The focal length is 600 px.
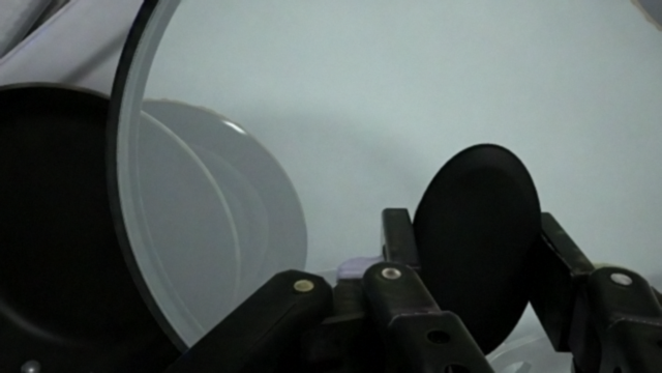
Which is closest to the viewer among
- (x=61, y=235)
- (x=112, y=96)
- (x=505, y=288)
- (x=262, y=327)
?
(x=262, y=327)

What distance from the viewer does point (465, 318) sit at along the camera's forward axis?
16.3 cm

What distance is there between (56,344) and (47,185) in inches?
4.40

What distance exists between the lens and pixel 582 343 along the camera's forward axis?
13.0 cm

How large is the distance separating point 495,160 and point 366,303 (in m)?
0.052

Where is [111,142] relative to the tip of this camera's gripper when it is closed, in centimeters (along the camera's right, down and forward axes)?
(-11.2, -3.0, 2.8)

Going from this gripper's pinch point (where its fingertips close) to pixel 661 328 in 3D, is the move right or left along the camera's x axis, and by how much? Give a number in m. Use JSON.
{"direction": "right", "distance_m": 0.017}

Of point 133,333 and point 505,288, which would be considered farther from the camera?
point 133,333

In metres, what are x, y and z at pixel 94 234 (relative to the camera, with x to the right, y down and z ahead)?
(-0.152, 0.031, 0.384)

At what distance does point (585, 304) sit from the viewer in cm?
12.9

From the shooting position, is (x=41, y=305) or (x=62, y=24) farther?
(x=41, y=305)

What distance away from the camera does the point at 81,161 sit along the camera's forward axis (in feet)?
1.205

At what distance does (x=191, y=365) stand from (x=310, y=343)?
2.9 centimetres

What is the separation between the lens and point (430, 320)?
101 millimetres

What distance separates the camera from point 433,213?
15.2 cm

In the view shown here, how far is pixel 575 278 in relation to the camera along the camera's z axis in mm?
133

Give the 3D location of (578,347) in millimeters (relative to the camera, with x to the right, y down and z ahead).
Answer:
(54, 35, 131)

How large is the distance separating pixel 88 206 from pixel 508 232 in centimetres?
29.9

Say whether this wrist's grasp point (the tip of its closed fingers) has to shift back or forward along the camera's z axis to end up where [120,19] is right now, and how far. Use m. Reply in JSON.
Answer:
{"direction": "forward", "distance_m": 0.176}

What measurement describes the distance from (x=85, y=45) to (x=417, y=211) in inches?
10.84

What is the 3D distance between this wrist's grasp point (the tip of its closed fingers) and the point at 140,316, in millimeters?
294

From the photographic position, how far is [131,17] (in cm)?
34.8

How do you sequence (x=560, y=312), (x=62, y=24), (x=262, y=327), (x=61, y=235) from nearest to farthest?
(x=262, y=327) → (x=560, y=312) → (x=62, y=24) → (x=61, y=235)

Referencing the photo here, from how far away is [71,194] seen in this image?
0.375 metres

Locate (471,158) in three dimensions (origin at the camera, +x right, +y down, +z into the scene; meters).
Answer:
(0.035, -0.007, 0.148)

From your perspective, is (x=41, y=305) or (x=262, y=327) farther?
(x=41, y=305)
